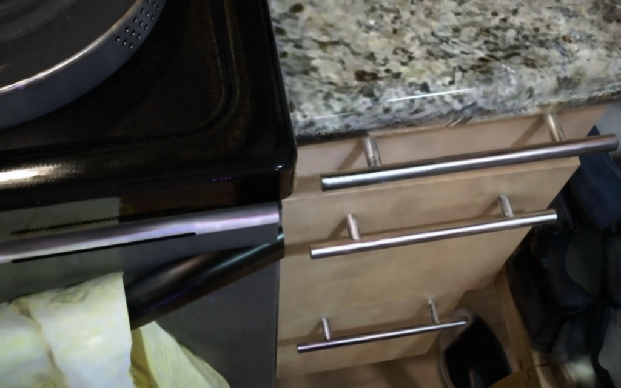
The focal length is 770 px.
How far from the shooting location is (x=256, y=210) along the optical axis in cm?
35.9

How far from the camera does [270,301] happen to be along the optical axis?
47.7cm

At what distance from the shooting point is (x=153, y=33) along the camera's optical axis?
360 mm

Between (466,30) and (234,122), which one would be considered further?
(466,30)

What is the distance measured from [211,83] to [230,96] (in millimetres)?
13

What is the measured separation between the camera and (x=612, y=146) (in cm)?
50.7

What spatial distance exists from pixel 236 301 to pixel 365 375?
78.1 centimetres

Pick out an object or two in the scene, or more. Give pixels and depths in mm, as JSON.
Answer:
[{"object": "drawer", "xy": [423, 215], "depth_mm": 637}]

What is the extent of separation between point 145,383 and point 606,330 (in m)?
0.492

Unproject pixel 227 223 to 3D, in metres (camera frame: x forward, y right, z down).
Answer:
(0.359, -0.039, 0.014)

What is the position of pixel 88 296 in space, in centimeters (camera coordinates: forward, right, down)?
(36.4, -10.5, 4.9)

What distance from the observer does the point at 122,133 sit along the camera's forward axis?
0.336 m

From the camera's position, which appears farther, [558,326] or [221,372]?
[558,326]

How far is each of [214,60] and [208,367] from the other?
0.267 meters

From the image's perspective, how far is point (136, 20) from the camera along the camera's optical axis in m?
0.340

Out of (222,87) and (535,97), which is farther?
(535,97)

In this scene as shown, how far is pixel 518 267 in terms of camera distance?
79.6cm

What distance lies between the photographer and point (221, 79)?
35.0cm
